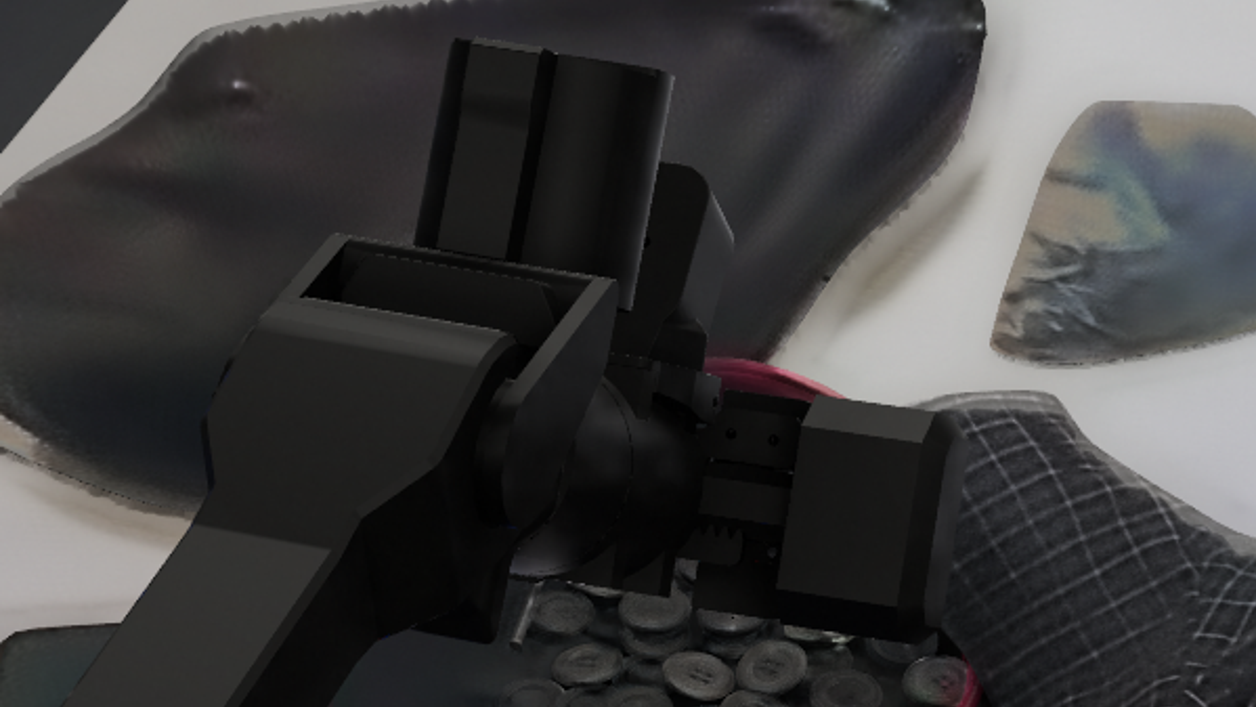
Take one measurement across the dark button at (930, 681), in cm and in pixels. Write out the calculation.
Actual span: about 2.2 cm
Edges: (901, 681), (966, 681)
Span in pixels = 966 - 901 = 65 px
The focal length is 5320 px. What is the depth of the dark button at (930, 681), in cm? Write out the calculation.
Depth = focal length * actual span / span in pixels = 5320 * 2.2 / 65 = 180.1 cm
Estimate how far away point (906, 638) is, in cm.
140.2
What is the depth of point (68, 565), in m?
1.893
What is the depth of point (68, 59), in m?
3.440
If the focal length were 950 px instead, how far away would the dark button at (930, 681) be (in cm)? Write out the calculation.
Depth = focal length * actual span / span in pixels = 950 * 2.2 / 65 = 32.2 cm
